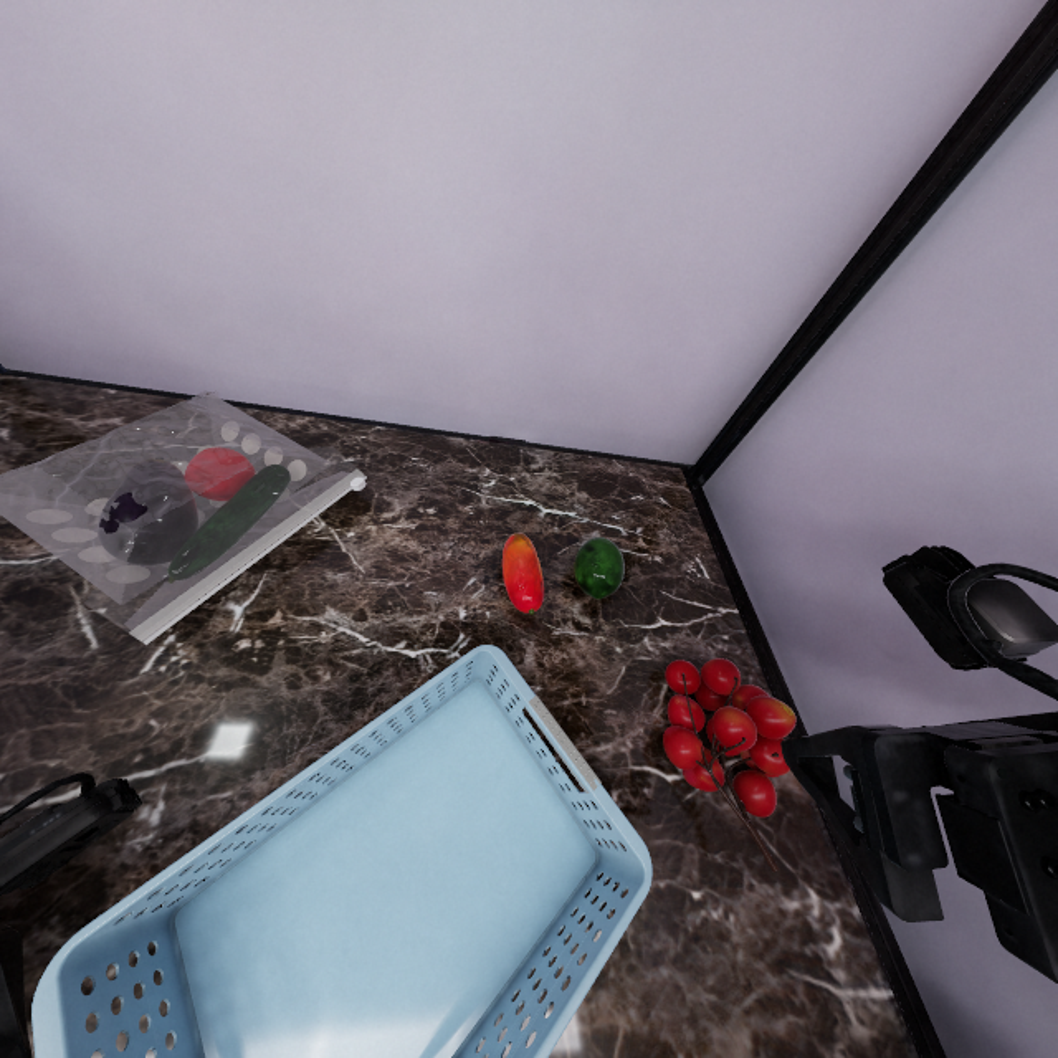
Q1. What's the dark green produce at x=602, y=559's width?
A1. 67 mm.

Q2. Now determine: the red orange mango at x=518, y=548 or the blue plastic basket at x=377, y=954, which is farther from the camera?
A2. The red orange mango.

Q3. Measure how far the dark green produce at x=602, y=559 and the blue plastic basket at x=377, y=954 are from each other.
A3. 383 mm.

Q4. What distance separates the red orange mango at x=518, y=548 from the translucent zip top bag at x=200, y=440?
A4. 399 mm.

